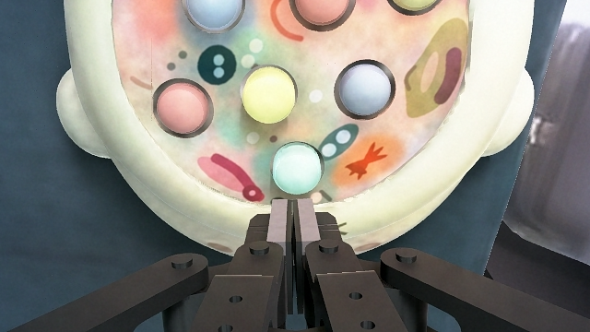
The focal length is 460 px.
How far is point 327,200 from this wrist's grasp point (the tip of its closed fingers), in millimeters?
59

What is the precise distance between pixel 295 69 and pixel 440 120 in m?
0.065

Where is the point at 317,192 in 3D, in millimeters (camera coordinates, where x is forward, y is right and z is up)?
(208, 10, -12)

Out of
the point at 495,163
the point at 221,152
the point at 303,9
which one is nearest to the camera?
the point at 303,9

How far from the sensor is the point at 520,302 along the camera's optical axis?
90 mm

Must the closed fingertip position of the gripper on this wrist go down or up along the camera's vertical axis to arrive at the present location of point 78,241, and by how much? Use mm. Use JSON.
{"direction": "down", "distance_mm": 22}

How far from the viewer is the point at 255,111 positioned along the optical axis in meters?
0.182

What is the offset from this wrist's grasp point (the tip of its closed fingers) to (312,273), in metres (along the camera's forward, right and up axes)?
(-0.050, 0.005, -0.001)

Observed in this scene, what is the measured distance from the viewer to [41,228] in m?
0.271

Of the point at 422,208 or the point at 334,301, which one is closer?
the point at 334,301

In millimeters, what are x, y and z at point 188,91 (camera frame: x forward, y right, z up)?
(186, -43, 30)

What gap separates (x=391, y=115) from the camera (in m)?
0.194

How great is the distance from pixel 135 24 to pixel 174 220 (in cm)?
10.2

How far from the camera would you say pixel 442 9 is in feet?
0.581

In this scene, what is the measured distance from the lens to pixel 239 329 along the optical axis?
75mm

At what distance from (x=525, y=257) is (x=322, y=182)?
1.417 ft

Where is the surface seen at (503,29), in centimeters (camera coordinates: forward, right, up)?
(18.2, 8.3, 5.4)

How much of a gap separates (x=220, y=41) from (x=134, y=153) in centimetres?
6.4

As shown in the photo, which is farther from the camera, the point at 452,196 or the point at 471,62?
the point at 452,196

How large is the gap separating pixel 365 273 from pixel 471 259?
0.217m

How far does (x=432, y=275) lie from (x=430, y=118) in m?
0.107

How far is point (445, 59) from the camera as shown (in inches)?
7.28

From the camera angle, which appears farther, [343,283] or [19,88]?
[19,88]

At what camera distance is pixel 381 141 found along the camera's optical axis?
199 mm

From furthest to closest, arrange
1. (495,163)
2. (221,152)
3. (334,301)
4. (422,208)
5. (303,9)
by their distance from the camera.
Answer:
(495,163), (422,208), (221,152), (303,9), (334,301)

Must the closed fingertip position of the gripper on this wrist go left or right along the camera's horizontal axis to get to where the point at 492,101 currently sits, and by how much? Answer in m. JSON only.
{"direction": "right", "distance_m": 0.084}

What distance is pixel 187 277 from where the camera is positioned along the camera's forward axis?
0.337 ft
